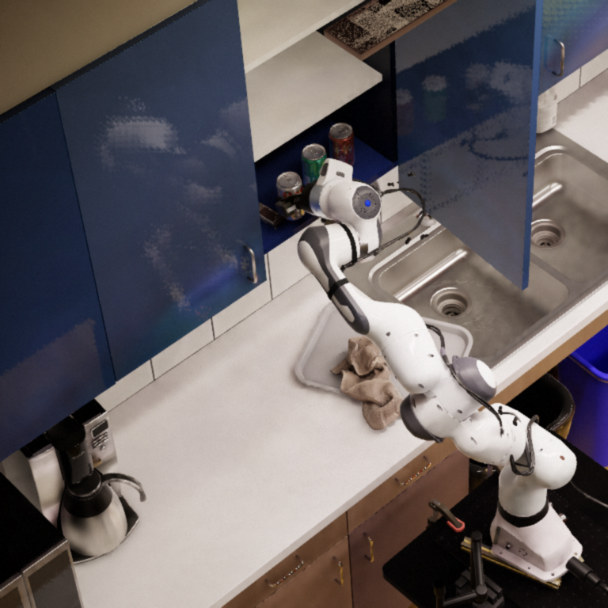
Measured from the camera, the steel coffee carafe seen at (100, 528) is 416 centimetres away.
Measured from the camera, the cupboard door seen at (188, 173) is 363 centimetres away.
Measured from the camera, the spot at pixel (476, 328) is 483 centimetres away.
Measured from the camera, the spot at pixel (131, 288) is 371 centimetres away.
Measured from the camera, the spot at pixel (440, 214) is 410 centimetres away.
